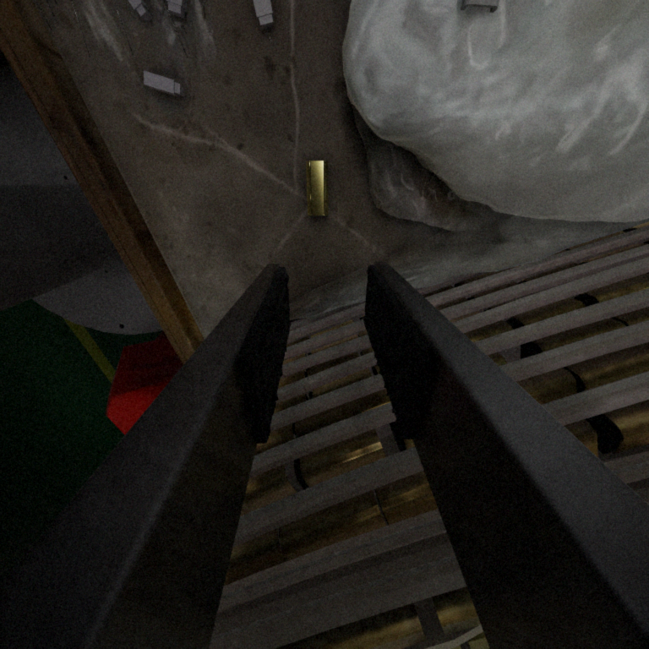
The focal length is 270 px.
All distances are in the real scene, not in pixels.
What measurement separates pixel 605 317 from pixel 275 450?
6.87 inches

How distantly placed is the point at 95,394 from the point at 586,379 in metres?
1.470

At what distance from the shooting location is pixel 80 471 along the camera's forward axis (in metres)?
1.339

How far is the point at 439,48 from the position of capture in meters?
0.125

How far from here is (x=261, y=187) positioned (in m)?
0.216

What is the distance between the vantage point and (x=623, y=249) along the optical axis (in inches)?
7.27

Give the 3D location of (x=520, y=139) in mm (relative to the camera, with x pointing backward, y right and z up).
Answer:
(-132, 95, 90)

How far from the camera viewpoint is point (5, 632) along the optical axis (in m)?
0.016

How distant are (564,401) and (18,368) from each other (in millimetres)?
1586

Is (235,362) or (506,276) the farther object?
(506,276)

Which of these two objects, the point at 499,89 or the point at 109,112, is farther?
the point at 109,112

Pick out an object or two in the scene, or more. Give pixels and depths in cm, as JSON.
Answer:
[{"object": "gold metal tube", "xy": [316, 177], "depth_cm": 20.2}, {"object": "loose white block", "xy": [161, 82], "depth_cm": 17.8}]

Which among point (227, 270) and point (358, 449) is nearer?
point (358, 449)

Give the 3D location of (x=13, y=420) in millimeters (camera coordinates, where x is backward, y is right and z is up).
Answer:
(-1171, -1336, -411)

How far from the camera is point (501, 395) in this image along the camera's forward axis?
1.29 inches

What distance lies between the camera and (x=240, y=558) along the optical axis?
106 millimetres

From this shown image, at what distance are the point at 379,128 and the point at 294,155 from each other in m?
0.078

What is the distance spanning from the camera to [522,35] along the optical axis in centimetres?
11.6
